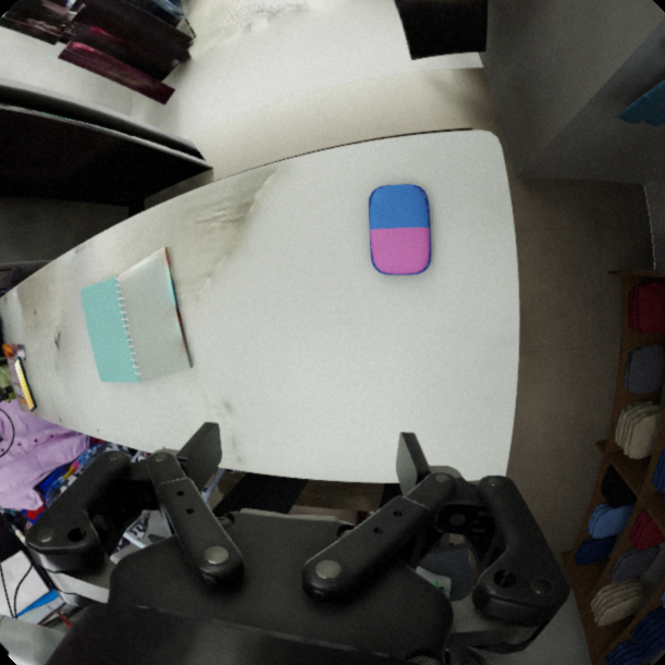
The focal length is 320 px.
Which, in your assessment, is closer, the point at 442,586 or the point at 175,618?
the point at 175,618

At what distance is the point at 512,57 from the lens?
804mm

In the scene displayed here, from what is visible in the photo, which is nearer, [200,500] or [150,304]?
[200,500]

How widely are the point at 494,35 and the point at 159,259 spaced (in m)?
1.659

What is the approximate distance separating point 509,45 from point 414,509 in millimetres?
1577

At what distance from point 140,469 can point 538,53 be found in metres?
1.359

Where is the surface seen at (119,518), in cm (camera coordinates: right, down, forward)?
(-8.1, 7.0, 8.7)

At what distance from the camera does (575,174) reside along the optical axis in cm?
110.0

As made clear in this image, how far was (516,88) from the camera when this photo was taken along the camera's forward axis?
90.0 cm

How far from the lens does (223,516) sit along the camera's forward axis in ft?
0.265

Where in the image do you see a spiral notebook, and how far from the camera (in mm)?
(105, 320), 449 mm

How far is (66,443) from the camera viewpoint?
98.9 cm

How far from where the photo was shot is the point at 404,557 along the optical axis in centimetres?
7.7

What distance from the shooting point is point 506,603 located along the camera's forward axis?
0.144ft

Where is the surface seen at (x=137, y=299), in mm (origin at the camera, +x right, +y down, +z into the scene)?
(-296, -50, 418)

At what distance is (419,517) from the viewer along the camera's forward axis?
0.074 meters

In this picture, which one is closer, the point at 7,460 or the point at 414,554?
the point at 414,554

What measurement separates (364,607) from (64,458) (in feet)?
5.107
